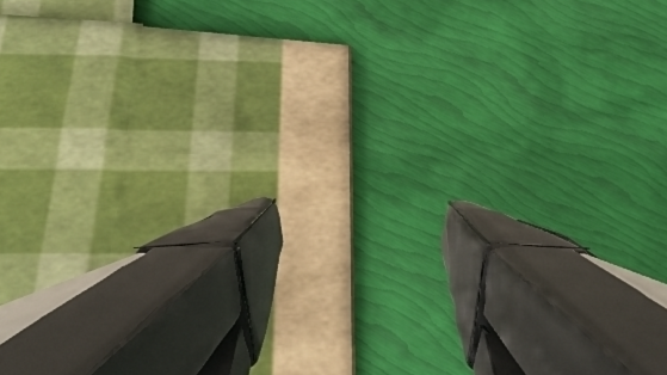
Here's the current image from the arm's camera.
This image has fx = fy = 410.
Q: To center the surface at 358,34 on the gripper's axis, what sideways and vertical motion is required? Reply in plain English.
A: Aligning the claw with the surface at 358,34 in gripper coordinates takes 0.1 in left and 0.7 in up.
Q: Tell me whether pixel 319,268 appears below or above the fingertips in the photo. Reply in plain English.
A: Pixel 319,268 appears below the fingertips in the photo.
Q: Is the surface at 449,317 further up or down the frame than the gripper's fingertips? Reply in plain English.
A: In the frame, the surface at 449,317 appears further down.
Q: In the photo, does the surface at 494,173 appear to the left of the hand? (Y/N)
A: N.
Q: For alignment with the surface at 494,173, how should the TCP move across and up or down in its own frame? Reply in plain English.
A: The sideways and vertical offset from the gripper's axis to the surface at 494,173 is 1.8 in right and 0.9 in down.
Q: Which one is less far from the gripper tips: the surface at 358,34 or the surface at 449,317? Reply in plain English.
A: Comparing the surface at 358,34 with the surface at 449,317, the fingertips are nearer to the surface at 449,317.
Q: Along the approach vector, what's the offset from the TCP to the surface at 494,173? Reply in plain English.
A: The gripper's remaining advance to be level with the surface at 494,173 is 2.2 in.
